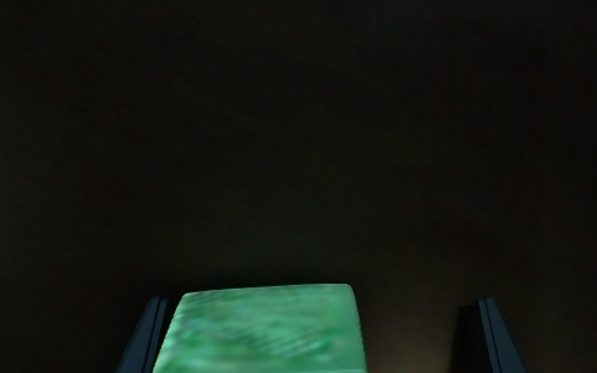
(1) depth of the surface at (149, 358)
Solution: 10.1 centimetres
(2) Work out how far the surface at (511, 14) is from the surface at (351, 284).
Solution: 5.2 centimetres
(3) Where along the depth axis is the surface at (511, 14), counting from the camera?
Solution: 10.3 centimetres
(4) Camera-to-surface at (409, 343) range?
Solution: 11.9 centimetres
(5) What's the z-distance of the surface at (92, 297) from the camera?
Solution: 11.6 centimetres
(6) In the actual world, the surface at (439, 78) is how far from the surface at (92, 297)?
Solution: 7.0 centimetres
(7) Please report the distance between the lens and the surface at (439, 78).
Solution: 10.6 centimetres
